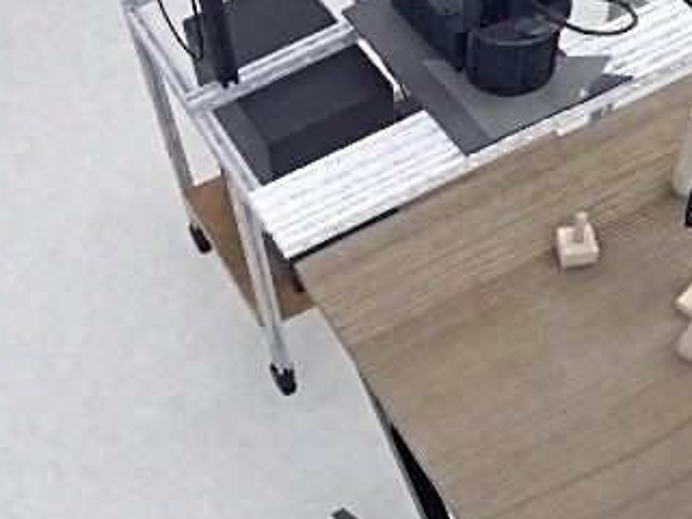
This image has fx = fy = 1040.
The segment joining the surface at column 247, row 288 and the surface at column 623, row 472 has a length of 688 mm.
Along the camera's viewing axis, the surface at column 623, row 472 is 834 mm out.
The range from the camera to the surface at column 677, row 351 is 892 mm.
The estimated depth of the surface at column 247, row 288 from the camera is 1414 mm.
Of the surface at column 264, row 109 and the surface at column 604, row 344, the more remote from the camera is the surface at column 264, row 109.
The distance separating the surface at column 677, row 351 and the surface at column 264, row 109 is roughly 528 mm.
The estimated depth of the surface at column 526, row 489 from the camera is 829 mm.
